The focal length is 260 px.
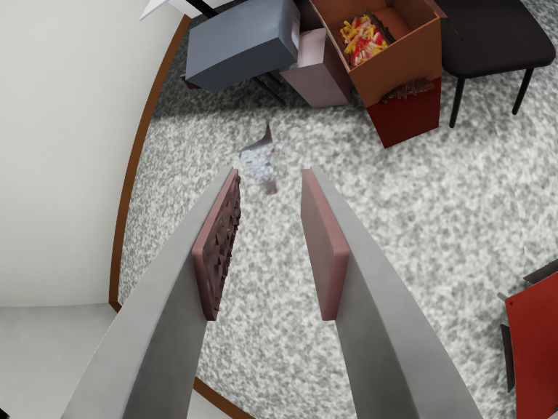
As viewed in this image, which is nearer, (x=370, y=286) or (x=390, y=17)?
(x=370, y=286)

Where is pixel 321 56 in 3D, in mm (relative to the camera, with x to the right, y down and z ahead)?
(159, -573, 848)

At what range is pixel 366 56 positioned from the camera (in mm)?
697

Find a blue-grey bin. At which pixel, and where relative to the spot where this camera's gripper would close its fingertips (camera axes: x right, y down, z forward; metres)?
(259, 51), offset (-0.062, -0.509, 0.640)

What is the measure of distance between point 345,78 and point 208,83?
2.000ft

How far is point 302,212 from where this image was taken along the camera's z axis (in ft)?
0.31

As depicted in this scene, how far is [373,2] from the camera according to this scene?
66.6 centimetres

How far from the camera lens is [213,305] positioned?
0.169ft

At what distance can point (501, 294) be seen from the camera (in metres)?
0.59

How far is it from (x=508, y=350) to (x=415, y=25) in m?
1.12

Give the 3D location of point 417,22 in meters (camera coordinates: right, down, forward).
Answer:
(0.397, -0.534, 0.534)

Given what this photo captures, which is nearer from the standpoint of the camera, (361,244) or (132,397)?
(132,397)

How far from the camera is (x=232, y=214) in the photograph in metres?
0.08

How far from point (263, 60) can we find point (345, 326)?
91.7 centimetres

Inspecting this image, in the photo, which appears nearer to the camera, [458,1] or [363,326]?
[363,326]

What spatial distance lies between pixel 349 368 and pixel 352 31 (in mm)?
983

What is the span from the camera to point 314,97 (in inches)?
44.07

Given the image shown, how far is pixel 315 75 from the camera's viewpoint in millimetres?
933
